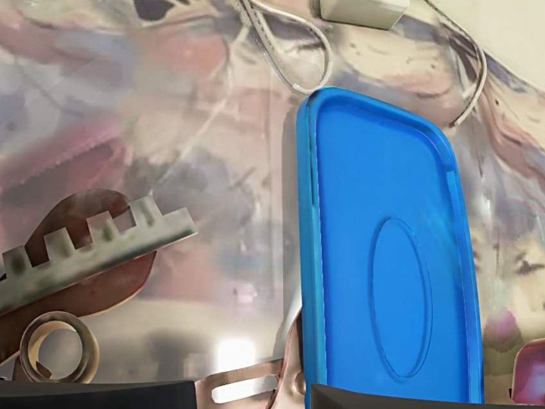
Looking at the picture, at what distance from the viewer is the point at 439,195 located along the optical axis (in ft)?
0.72

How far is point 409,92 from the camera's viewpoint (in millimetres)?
246

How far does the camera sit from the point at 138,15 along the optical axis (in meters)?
0.21

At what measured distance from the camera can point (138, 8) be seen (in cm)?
21.1

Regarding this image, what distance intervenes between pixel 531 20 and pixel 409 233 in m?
0.31

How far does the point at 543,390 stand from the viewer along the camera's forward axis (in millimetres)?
153

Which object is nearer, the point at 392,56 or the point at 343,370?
the point at 343,370

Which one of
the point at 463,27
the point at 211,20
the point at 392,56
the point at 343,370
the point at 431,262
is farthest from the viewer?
the point at 463,27

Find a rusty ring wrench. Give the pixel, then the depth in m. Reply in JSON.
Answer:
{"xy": [43, 326], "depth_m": 0.130}

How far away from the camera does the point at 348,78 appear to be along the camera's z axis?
0.768 ft

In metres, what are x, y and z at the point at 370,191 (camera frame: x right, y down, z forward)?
(0.046, -0.006, 0.198)

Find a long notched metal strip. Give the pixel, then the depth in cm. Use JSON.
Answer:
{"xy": [53, 273], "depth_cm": 14.6}

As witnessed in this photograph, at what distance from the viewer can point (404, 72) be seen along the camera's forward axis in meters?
0.25

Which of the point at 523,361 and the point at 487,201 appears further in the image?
the point at 487,201

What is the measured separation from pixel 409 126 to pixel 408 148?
0.01 metres

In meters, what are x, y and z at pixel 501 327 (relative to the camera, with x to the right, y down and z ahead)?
(0.130, 0.069, 0.209)

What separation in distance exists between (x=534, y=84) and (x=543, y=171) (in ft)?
0.29

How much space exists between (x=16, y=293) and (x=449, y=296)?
19.7 centimetres

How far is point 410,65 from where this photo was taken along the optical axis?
10.02 inches
